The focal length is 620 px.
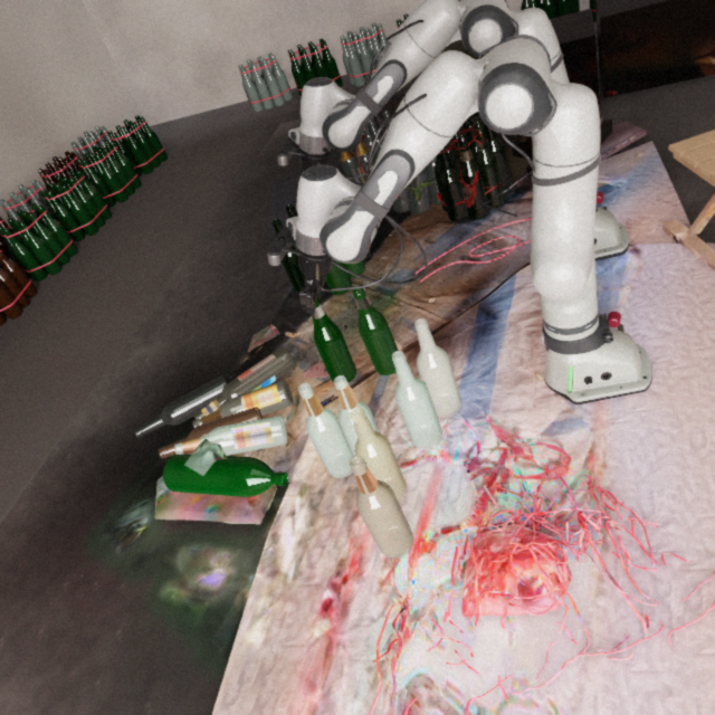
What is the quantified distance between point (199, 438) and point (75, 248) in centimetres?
187.1

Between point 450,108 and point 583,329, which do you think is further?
point 583,329

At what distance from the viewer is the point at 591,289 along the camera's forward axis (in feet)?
4.054

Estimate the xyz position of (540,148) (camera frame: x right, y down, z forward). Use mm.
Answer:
(306, -351, 1043)

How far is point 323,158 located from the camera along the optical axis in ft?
5.491

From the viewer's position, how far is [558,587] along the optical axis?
1039mm

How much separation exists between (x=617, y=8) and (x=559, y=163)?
5.560 feet

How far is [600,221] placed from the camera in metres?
1.661

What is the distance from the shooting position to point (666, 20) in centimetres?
222.5

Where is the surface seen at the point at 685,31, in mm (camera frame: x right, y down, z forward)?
(1177, -1169, 2236)

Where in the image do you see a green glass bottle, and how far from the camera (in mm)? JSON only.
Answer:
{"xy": [326, 345], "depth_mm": 1513}

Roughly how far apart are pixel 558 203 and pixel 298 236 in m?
0.525

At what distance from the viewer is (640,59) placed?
2.326 m

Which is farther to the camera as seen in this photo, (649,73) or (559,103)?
(649,73)

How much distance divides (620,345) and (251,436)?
2.781 ft

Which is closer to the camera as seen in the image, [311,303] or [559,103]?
[559,103]

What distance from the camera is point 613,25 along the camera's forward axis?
2.268 m

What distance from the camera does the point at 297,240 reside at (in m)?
1.322
